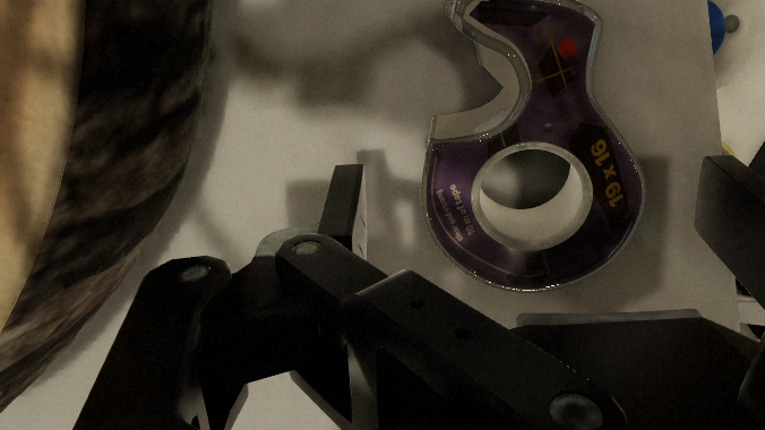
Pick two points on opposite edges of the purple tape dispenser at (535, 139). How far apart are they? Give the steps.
True size ~ 5.5 cm
Edge pixels: (431, 124), (633, 153)
Size in pixels = sqrt((633 - 431)**2 + (153 - 124)**2) = 204 px
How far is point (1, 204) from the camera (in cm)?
11.6
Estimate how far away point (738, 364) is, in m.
0.09
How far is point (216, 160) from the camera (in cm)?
18.0
